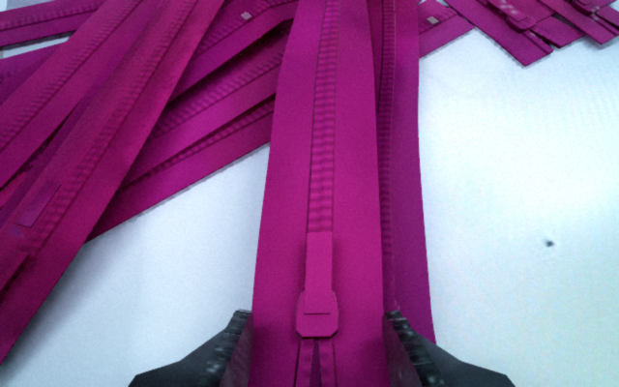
Input: Work out how far the pink zipper seen at <103, 154> is from the camera's viewpoint. Give it in meters. Reply in plain English.
Output: 0.151 m.
Input: When you look at this photo, can you tell me which of the two, the spot at <329, 93> or the spot at <243, 43>, is positioned farther away from the camera that took it? Reply in plain English.
Output: I think the spot at <243, 43>.
Input: Quick one: depth of the spot at <424, 238> in meters? Reply in plain English.
Output: It's 0.144 m away.
Input: Is the spot at <70, 50> or the spot at <405, 211> the nearer one? Reply in plain English.
Output: the spot at <405, 211>
Input: Less than 0.079 m from the camera: is that where the spot at <61, 130> is?
Output: nope
Input: Tell me if the spot at <395, 326> is beyond 0.05 m from the camera.
Output: yep
